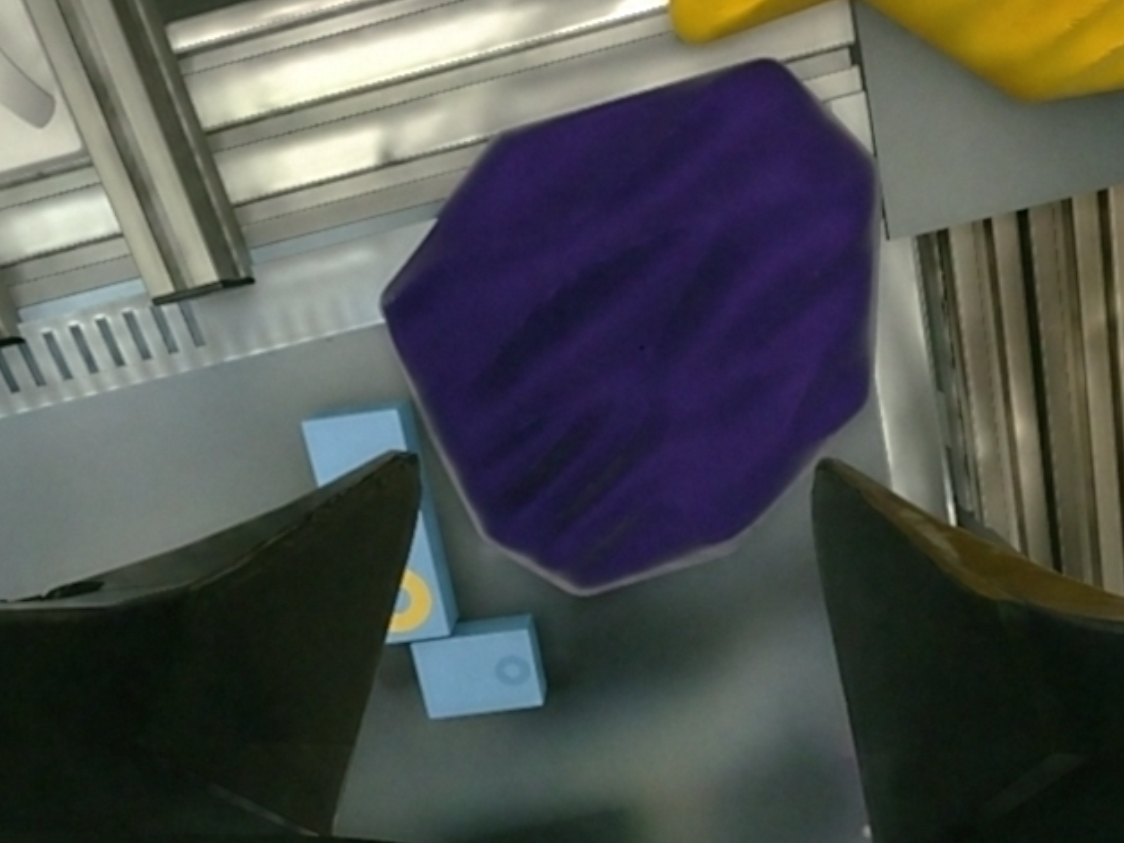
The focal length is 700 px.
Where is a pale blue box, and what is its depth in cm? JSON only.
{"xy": [482, 668], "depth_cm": 33.4}
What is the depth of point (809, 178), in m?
0.284
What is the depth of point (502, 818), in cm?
37.4
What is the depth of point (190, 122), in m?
0.275
